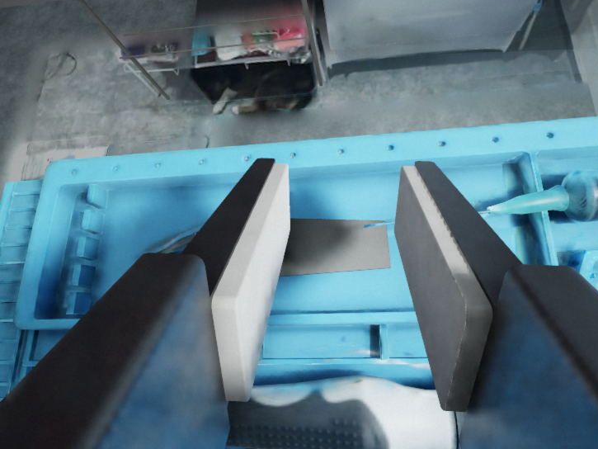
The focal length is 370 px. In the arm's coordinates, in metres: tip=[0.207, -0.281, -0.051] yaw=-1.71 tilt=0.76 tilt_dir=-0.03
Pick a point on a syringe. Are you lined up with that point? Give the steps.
Syringe: pixel (591, 203)
Where the gripper would land if it went straight down: (349, 227)
Error right in the picture ≈ 0.062 m
Error up in the picture ≈ 0.004 m
Picture right, in the arm's axes = (cos(yaw), sin(yaw)) = (cos(-1.71), sin(-1.71)) = (-0.139, -0.990)
Picture up, in the arm's axes = (-sin(yaw), cos(yaw)) = (0.990, -0.139)
Move = error right × picture right + error up × picture up = 0.062 × (-0.139, -0.990) + 0.004 × (0.990, -0.139) = (-0.005, -0.062) m
New position = tip + move = (0.207, -0.281) + (-0.005, -0.062) = (0.202, -0.343) m
Distance to move = √((-0.005)² + (-0.062)²) = 0.062 m
Lined up (within 0.02 m)? 0.062 ≥ 0.02, so no
